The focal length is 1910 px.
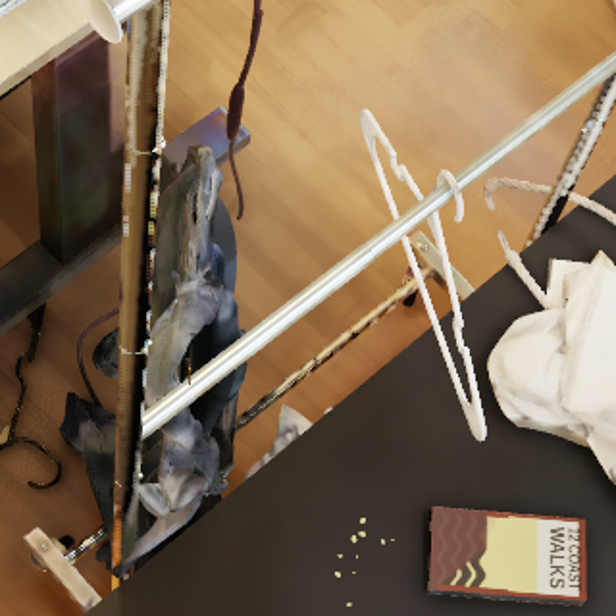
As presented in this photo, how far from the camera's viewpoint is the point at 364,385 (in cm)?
231.0

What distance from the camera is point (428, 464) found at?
227.6 cm

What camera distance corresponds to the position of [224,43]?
3.02 m

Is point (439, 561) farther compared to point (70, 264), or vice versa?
point (70, 264)

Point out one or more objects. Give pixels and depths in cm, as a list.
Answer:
- white coat hanger [434, 220]: 203.9 cm

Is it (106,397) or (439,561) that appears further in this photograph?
(106,397)

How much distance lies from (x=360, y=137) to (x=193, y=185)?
1.01 m

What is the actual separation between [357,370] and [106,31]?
173.1cm

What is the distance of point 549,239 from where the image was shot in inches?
95.19

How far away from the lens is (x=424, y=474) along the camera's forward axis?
227.1 cm

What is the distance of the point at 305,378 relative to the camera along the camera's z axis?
8.811 feet

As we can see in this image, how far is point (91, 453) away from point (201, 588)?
49.5 cm

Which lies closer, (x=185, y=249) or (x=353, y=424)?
(x=185, y=249)

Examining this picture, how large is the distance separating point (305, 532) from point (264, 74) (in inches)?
39.32

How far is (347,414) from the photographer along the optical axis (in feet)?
7.52

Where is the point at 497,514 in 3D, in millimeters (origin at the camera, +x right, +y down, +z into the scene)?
(222, 243, 2237)

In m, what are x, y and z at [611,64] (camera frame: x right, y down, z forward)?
(0.324, -0.261, 2.041)

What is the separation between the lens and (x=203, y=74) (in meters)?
2.99
